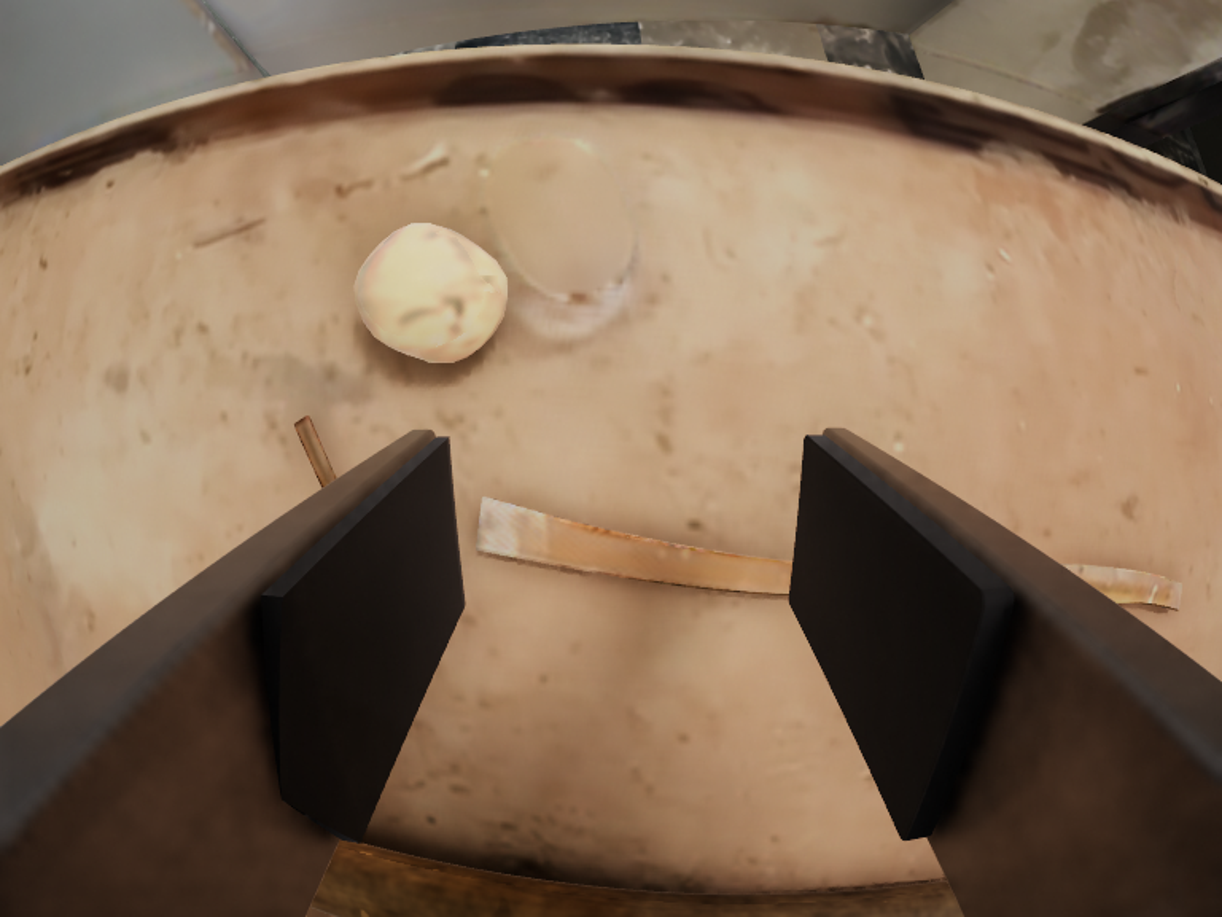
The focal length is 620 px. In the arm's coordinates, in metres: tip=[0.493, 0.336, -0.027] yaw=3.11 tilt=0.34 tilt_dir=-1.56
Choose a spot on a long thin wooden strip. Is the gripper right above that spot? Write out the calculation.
Long thin wooden strip: pixel (549, 537)
Going straight down, the gripper lands at: (629, 514)
Gap right in the image ≈ -0.019 m
Gap up in the image ≈ -0.006 m
Image right, in the arm's axes = (cos(yaw), sin(yaw)) = (cos(3.11), sin(3.11)) = (-1.000, 0.032)
Image up, in the arm's axes = (-sin(yaw), cos(yaw)) = (-0.032, -1.000)
Move = gap right * image right + gap up * image up = -0.019 * (-1.000, 0.032) + (-0.006) * (-0.032, -1.000) = (0.019, 0.005) m
Target = tip + move = (0.493, 0.336) + (0.019, 0.005) = (0.512, 0.341) m
Distance to move = sqrt(0.019^2 + 0.005^2) = 0.01965 m
Lined up (within 0.02 m)? 0.01965 < 0.02, so yes
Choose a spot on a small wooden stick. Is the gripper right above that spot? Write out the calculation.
Small wooden stick: pixel (312, 449)
Going straight down, the gripper lands at: (629, 514)
Gap right in the image ≈ -0.082 m
Gap up in the image ≈ 0.015 m
Image right, in the arm's axes = (cos(yaw), sin(yaw)) = (cos(3.11), sin(3.11)) = (-1.000, 0.032)
Image up, in the arm's axes = (-sin(yaw), cos(yaw)) = (-0.032, -1.000)
Move = gap right * image right + gap up * image up = -0.082 * (-1.000, 0.032) + 0.015 * (-0.032, -1.000) = (0.082, -0.018) m
Target = tip + move = (0.493, 0.336) + (0.082, -0.018) = (0.575, 0.318) m
Distance to move = sqrt(0.082^2 + (-0.018)^2) = 0.084 m
Lined up (within 0.02 m)? 0.084 >= 0.02, so no
